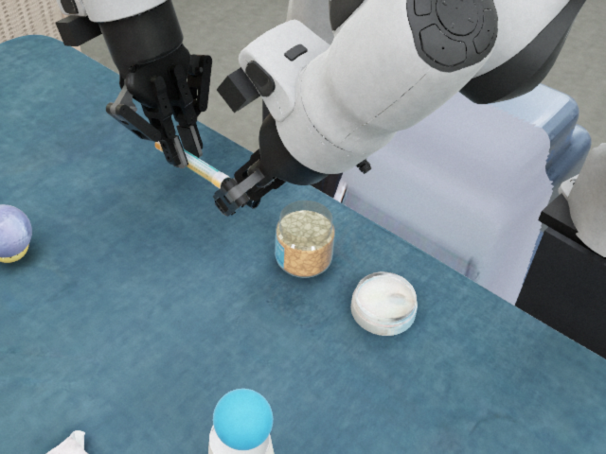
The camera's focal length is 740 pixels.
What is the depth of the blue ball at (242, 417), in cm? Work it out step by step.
Actual size: about 4.9 cm
Endpoints: (242, 388), (242, 449)
Size in pixels = 449 - 388 = 61 px
Depth = focal length * actual size / size in pixels = 740 * 4.9 / 61 = 59.4 cm
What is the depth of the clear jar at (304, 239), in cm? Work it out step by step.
Actual size: about 8.9 cm
Endpoints: (303, 277), (306, 200)
Size in pixels = sqrt((306 - 303)^2 + (277 - 200)^2) = 77 px
Depth = focal length * actual size / size in pixels = 740 * 8.9 / 77 = 85.5 cm
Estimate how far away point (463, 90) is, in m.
0.594
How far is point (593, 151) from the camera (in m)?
0.874
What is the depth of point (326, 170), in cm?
60.0
